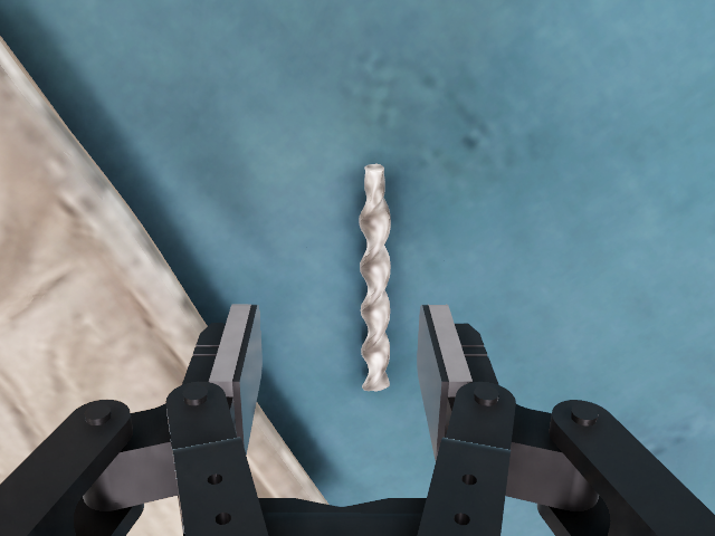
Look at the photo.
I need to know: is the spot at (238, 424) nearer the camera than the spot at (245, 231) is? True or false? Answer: true
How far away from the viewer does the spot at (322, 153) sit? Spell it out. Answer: two hundred eleven millimetres
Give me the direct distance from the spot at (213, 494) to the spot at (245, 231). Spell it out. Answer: one hundred seventeen millimetres
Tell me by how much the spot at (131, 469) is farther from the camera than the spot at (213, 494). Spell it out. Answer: twenty-six millimetres
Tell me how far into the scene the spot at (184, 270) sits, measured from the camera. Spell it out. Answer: two hundred twenty-eight millimetres
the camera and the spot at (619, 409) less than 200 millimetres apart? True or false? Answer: false
